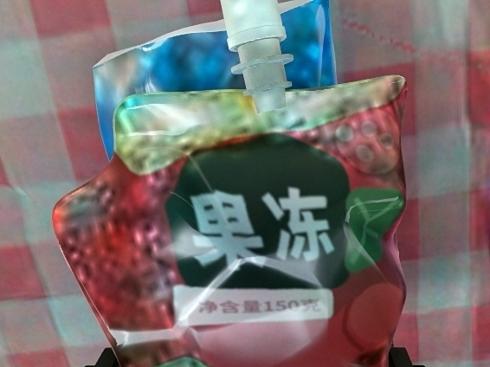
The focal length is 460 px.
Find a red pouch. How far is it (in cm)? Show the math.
Location: (191, 254)
Endpoints: (53, 226), (397, 226)
Size in the image = 397 - 53 = 344 px
True size ~ 9.3 cm
Distance from the camera = focal length * true size / size in the image = 460 * 9.3 / 344 = 12.4 cm
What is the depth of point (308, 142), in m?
0.119
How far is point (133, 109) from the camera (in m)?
0.120
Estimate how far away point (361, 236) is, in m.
0.119
